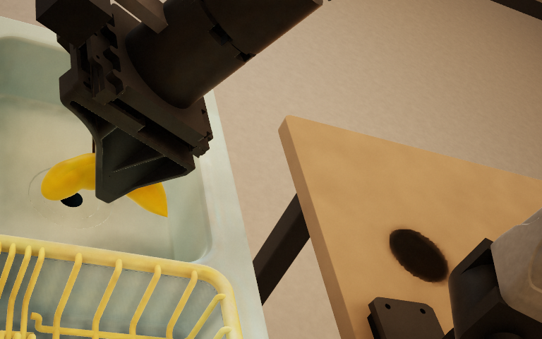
The real-world distance between the yellow banana at [65, 176] and the yellow dish rack at [61, 252] is approximately 65 millimetres.
Measured in 3D, the distance from the surface at [391, 205] to the surface at [123, 302] is 428 millimetres.
The distance from the camera to the surface at [221, 195] comes out to 531 millimetres.
